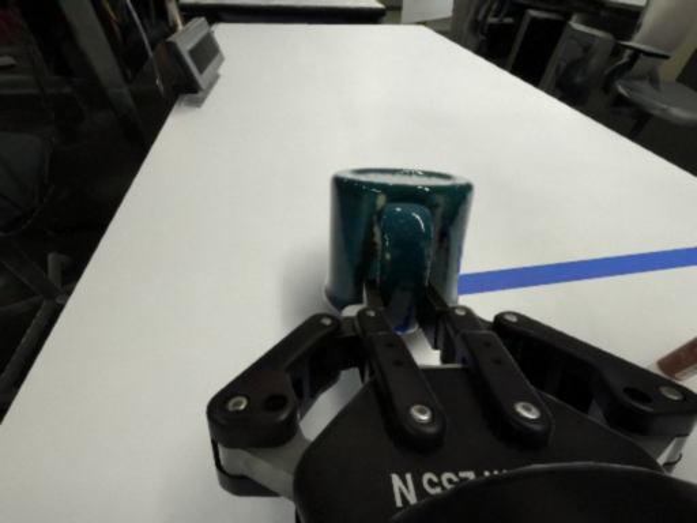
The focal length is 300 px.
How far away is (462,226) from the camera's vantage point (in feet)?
0.619

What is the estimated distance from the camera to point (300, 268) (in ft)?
0.939

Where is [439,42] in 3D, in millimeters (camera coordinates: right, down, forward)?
(291, -703, 982)

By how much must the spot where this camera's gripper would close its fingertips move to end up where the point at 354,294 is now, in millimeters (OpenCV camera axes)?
(-22, 3, 28)

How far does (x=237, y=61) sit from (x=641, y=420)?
92.8 cm

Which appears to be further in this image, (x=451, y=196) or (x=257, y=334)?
(x=257, y=334)

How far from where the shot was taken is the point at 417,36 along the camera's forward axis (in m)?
1.044

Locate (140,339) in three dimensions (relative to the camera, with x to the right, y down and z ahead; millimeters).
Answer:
(-157, 59, 231)

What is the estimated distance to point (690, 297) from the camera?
279 millimetres

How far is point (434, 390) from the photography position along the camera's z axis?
3.46 inches

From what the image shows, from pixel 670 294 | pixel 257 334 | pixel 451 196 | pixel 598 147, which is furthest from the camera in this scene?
pixel 598 147

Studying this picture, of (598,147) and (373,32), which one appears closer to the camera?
(598,147)

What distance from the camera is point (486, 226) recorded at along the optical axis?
34.0cm

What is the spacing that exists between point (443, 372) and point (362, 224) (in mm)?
106

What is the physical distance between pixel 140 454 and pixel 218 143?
404 millimetres

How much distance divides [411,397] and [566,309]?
0.256m

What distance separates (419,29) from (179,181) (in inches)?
46.08

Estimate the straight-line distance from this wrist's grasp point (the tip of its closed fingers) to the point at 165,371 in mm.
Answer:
171

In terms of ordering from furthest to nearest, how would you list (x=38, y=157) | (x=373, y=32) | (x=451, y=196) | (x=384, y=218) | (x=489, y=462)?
1. (x=373, y=32)
2. (x=38, y=157)
3. (x=451, y=196)
4. (x=384, y=218)
5. (x=489, y=462)

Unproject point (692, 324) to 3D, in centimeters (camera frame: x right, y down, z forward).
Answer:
(29.1, 5.4, 25.8)

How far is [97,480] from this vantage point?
0.562 ft

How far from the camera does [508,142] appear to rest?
491 mm

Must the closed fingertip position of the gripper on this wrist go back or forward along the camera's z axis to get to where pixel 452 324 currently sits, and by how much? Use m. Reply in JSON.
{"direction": "back", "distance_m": 0.055}

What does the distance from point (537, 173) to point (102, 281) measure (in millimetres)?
523

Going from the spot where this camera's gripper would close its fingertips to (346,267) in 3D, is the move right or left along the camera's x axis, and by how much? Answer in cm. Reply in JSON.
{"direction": "left", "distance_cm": 2.8}

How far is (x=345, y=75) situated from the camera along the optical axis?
2.317ft

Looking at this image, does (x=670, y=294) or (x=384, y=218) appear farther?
(x=670, y=294)
